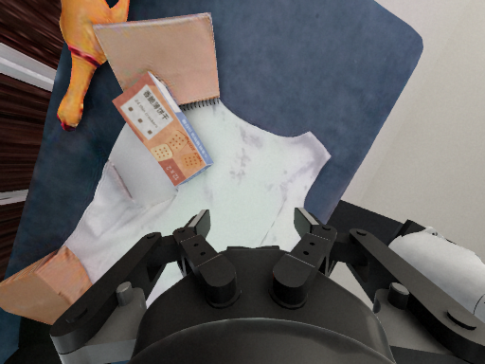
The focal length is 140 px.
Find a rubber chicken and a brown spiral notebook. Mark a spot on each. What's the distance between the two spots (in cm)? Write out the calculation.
Rubber chicken: pixel (74, 30), depth ~ 23.9 cm
Brown spiral notebook: pixel (126, 47), depth ~ 25.9 cm
Difference across the image ~ 7.1 cm
Depth difference = 25.9 - 23.9 = 2.0 cm
Total distance = sqrt(difference across the image**2 + depth difference**2) = sqrt(7.1**2 + 2.0**2) = 7.4 cm
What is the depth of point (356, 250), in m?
0.087
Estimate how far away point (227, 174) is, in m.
0.339
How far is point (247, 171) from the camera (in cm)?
34.0
